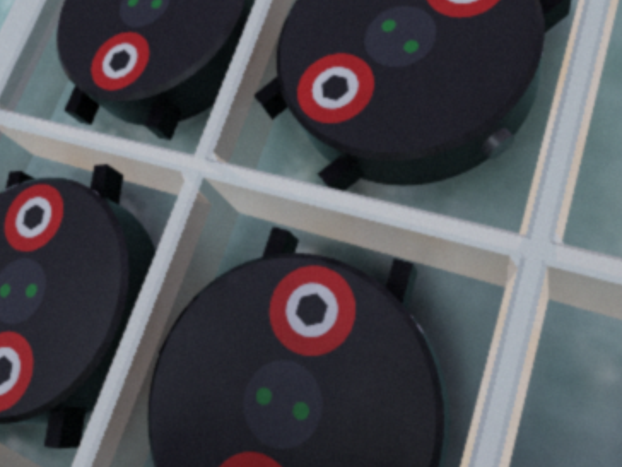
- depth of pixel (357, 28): 10.5 cm
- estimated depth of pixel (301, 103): 10.4 cm
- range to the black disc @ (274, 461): 9.0 cm
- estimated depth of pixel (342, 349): 9.1 cm
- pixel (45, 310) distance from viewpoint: 10.7 cm
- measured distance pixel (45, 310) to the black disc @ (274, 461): 4.9 cm
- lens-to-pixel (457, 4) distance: 10.1 cm
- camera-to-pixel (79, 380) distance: 10.2 cm
